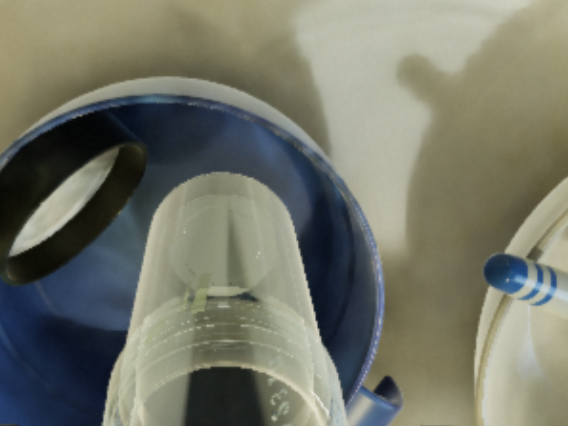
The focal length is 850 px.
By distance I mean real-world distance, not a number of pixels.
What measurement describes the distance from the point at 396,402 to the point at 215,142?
0.086m

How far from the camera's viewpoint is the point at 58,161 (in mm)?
193

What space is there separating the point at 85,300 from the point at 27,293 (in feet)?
0.056

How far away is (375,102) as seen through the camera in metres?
0.242

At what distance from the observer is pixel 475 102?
0.244 meters

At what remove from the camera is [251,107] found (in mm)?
195

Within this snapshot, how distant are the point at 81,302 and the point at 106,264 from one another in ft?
0.048

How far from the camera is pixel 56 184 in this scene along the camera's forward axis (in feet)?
0.626

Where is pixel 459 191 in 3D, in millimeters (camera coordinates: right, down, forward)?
(51, -6, 253)

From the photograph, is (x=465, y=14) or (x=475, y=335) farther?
(x=475, y=335)

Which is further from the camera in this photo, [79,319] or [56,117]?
[79,319]

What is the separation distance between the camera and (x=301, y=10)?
0.231m

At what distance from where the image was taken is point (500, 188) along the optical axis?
25.3cm

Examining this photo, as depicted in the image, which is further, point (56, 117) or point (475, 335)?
point (475, 335)

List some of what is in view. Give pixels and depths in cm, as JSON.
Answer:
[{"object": "clear container", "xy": [224, 402], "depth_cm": 20.2}]

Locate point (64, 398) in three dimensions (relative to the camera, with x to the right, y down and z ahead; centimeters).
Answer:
(-6.2, 5.3, 24.0)

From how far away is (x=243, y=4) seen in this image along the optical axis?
0.754ft

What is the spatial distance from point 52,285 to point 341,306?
3.37 inches
